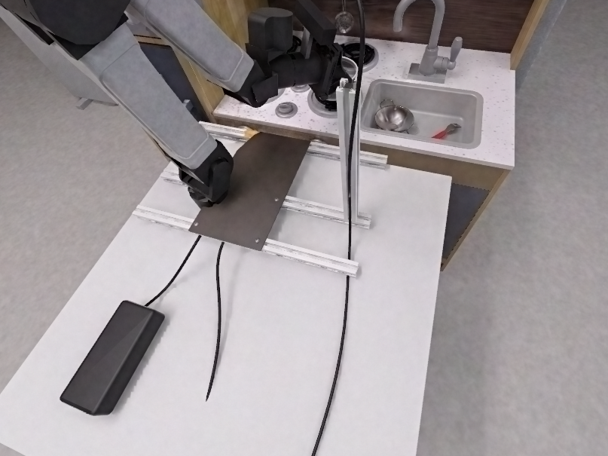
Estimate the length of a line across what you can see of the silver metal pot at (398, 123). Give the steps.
Physical span ≈ 9.4 cm
Opposite edges: (376, 110), (411, 125)
Span in pixels = sqrt((411 - 376)^2 + (125 - 110)^2) = 38 px
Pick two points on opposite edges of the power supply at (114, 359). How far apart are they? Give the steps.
Physical span ≈ 6.3 cm
Opposite edges: (92, 346), (134, 371)
Span in pixels = sqrt((134 - 92)^2 + (371 - 346)^2) = 49 px
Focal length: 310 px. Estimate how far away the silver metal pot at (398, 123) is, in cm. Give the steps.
Depth = focal length * physical span / span in pixels = 310 * 9.4 / 38 = 76.7 cm
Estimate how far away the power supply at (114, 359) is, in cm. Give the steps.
Depth = focal length * physical span / span in pixels = 310 * 6.3 / 49 = 39.9 cm
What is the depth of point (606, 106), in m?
1.510
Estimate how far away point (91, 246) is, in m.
1.280
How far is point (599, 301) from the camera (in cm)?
103.9
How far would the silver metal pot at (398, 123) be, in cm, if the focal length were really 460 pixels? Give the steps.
Depth = focal length * physical span / span in pixels = 460 * 9.4 / 38 = 113.8 cm
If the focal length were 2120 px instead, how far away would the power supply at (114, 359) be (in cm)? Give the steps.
Depth = focal length * physical span / span in pixels = 2120 * 6.3 / 49 = 272.6 cm
